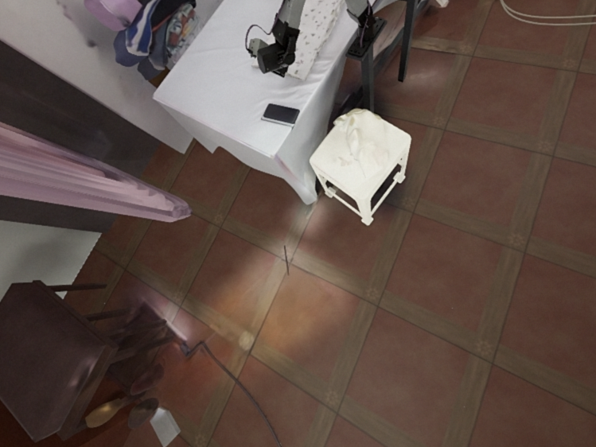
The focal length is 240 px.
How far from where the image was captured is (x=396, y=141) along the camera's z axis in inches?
40.03

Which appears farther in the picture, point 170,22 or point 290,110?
point 170,22

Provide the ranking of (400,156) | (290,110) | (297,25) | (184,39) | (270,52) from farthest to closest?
(184,39), (400,156), (290,110), (270,52), (297,25)

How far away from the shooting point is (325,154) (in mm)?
1108

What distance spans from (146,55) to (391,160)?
54.11 inches

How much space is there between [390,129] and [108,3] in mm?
1414

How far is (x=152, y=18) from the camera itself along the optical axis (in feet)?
3.815

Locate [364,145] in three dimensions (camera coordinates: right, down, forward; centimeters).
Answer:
(30.9, -37.0, 102.8)

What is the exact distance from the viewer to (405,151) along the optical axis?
105.2 cm

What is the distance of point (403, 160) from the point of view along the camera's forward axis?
4.164ft

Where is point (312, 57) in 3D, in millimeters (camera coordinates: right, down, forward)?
(65, -732, 955)

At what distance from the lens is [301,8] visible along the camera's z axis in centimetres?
66.4

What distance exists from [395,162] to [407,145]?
95 mm

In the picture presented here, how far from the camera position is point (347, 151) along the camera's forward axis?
107.7 centimetres

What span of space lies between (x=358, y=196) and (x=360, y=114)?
1.267 feet

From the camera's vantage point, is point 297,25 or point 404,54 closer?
point 297,25

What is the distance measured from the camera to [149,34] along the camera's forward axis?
1.181m

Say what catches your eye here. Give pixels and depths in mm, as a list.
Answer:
- black phone (276, 114): 972 mm
- white plastic stool (339, 169): 1077 mm
